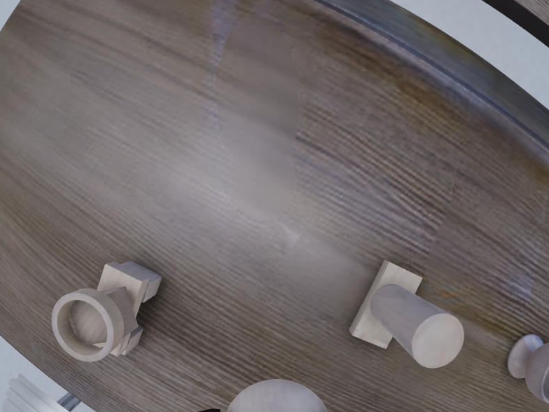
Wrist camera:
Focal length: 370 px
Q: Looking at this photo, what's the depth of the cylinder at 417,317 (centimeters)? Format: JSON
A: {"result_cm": 17.5}
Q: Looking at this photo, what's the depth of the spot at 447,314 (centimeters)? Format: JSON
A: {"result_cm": 16.7}
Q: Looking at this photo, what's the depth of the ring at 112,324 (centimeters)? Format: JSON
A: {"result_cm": 18.3}
